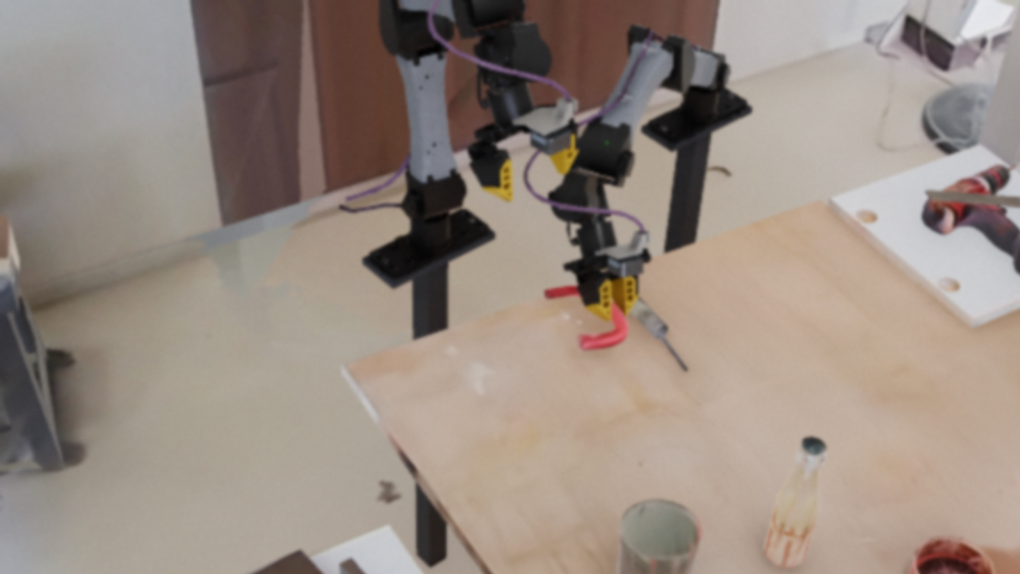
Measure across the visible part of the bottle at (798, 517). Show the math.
True size ≈ 5.5 cm
Opposite edges: (773, 511), (816, 522)
Size in pixels = √((816 − 773)² + (522 − 511)²) = 44 px
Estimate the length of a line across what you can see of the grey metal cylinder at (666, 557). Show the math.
True size ≈ 9.7 cm
Opposite edges: (618, 546), (694, 564)
Size in pixels = √((694 − 618)² + (564 − 546)²) = 78 px
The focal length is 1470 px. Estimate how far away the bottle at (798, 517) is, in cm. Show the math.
Depth = focal length × true size ÷ size in pixels = 1470 × 5.5 ÷ 44 = 183.8 cm
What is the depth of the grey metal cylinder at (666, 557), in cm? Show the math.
Depth = focal length × true size ÷ size in pixels = 1470 × 9.7 ÷ 78 = 182.8 cm
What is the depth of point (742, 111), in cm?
270.8
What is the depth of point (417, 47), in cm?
212.6
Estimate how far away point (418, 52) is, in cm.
214.7
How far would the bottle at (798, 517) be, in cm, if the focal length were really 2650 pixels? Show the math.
Depth = focal length × true size ÷ size in pixels = 2650 × 5.5 ÷ 44 = 331.2 cm
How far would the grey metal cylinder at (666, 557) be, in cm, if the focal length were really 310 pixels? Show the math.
Depth = focal length × true size ÷ size in pixels = 310 × 9.7 ÷ 78 = 38.6 cm
